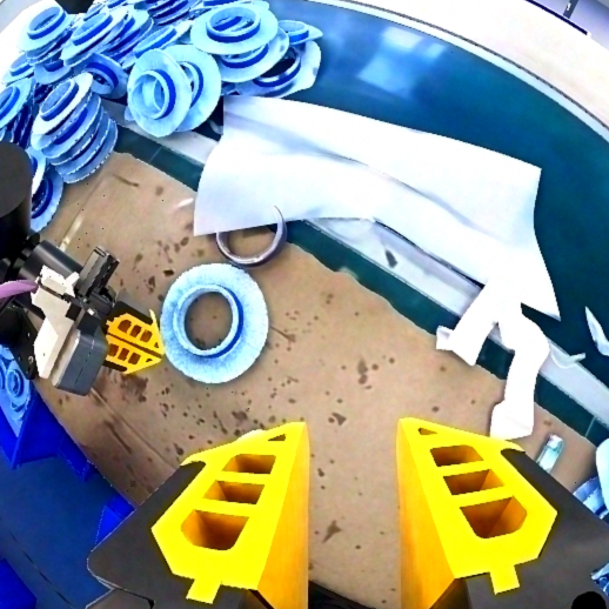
the white sheet @ [454, 203] depth (cm) ... 33.0
the white crumpled strip @ [512, 322] distance to camera (cm) ... 29.1
est. distance the white sheet @ [454, 203] to the light blue flanged ring @ [249, 310] (cm) ... 26.2
sensor-to-light blue flanged ring @ [249, 310] distance (cm) ... 33.9
